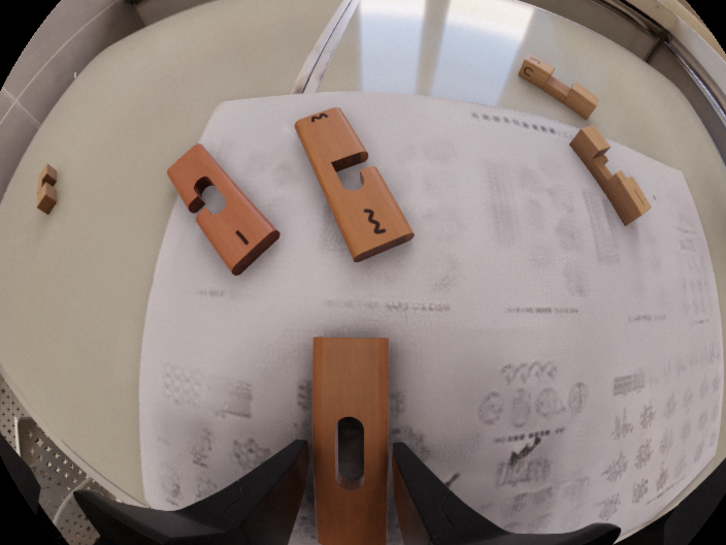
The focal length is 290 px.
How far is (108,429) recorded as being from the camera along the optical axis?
0.104 meters

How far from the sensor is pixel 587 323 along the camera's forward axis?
111 mm

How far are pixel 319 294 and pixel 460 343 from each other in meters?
0.064

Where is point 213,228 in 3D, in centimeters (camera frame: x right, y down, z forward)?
(-7.2, -2.1, 12.4)

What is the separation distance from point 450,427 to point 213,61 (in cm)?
33.0

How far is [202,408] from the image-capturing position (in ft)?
0.354

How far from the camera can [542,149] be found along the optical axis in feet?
0.469

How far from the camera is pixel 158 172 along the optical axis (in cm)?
15.3

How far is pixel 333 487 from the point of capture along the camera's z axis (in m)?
0.085

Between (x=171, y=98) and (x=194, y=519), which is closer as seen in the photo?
(x=194, y=519)

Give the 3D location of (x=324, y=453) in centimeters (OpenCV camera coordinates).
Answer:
(-1.5, 6.6, 9.0)

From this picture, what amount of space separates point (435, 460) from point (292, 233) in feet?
0.392

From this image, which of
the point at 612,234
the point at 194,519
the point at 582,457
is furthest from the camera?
the point at 612,234

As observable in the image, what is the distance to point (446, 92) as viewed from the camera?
0.529 ft

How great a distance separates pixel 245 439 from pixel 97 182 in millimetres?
234

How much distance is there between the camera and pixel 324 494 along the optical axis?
3.32 inches

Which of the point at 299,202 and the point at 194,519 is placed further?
the point at 299,202
